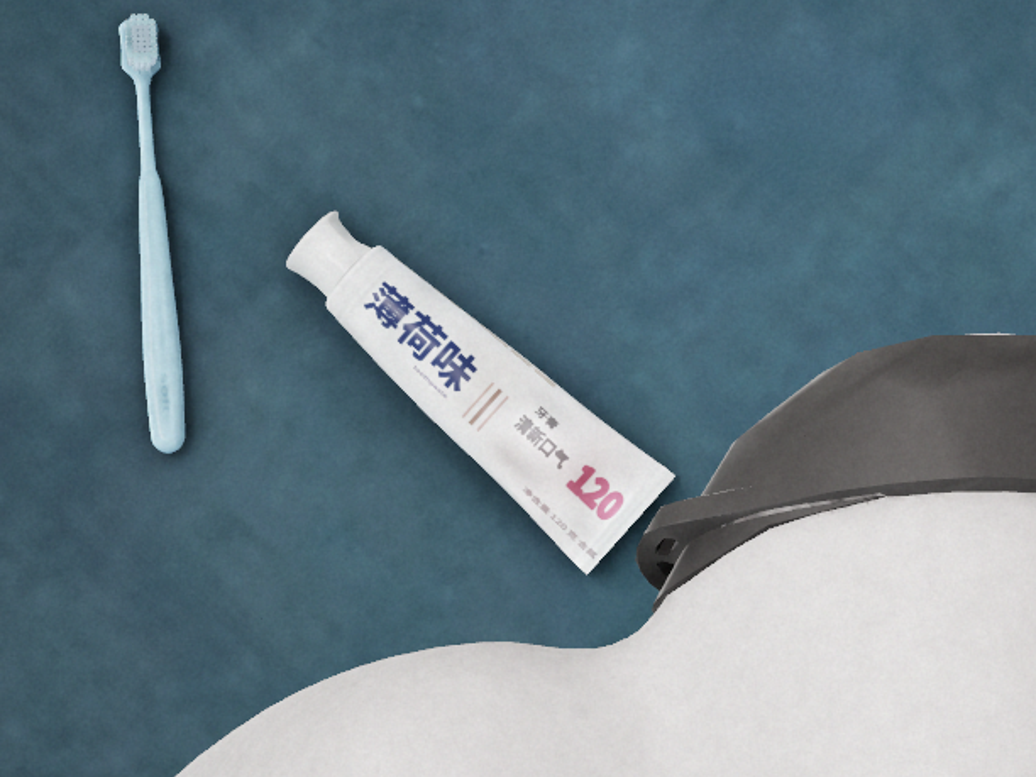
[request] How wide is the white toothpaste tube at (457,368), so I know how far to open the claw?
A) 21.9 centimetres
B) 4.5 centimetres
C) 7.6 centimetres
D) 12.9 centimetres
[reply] B
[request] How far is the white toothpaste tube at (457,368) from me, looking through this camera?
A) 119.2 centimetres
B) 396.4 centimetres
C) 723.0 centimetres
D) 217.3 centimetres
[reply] A
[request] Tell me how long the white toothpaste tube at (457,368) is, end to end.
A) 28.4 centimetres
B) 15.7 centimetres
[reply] B
